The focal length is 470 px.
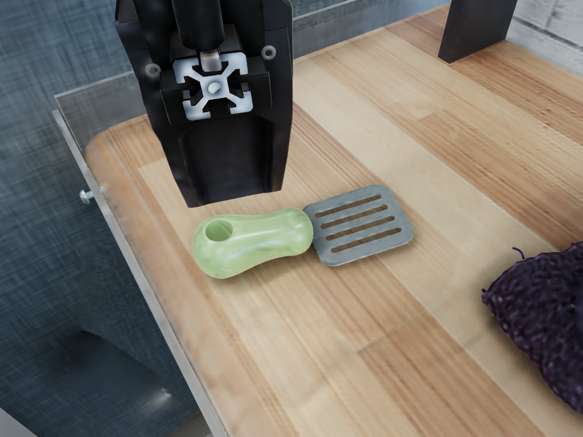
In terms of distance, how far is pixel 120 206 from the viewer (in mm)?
210

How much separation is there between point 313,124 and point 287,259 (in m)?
0.086

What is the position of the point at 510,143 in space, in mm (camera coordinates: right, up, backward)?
(104, 35, -225)

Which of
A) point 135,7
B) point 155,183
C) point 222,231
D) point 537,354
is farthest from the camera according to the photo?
point 155,183

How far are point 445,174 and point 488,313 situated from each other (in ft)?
0.232

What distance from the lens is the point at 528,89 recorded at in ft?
0.830

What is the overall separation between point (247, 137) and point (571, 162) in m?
0.176

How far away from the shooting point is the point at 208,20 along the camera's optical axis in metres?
0.064

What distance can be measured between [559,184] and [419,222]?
0.066m

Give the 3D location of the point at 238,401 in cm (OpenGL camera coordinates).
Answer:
(-1.7, -5.8, -14.9)

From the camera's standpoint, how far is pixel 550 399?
14.5 centimetres

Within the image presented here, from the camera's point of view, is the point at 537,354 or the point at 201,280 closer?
the point at 537,354

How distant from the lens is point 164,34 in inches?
2.79

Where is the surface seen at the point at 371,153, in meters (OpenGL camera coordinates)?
(0.038, 0.031, -0.225)

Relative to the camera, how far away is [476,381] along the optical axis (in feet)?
0.492

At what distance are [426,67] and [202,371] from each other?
0.682 ft

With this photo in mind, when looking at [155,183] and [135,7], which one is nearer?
[135,7]

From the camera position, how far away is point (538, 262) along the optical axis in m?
0.163

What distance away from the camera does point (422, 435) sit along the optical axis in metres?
0.140

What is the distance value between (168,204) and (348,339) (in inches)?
3.91

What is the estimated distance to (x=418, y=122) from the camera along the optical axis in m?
0.239

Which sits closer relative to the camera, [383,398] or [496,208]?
[383,398]

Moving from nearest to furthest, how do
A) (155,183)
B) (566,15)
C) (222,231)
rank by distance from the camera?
(222,231) → (155,183) → (566,15)
